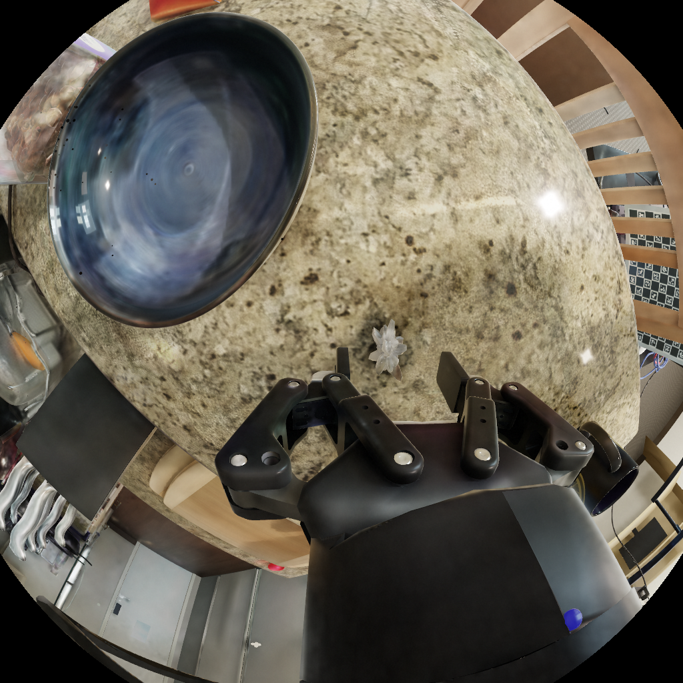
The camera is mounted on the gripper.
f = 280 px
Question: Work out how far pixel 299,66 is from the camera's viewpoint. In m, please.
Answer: 0.081 metres

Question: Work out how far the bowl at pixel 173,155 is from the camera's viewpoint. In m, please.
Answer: 0.137 metres

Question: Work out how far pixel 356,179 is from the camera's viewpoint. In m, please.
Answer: 0.160 metres

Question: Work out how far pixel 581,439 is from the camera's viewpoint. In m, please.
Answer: 0.075 metres

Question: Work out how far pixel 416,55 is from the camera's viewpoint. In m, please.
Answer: 0.119 metres

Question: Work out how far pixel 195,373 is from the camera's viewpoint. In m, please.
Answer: 0.214 metres

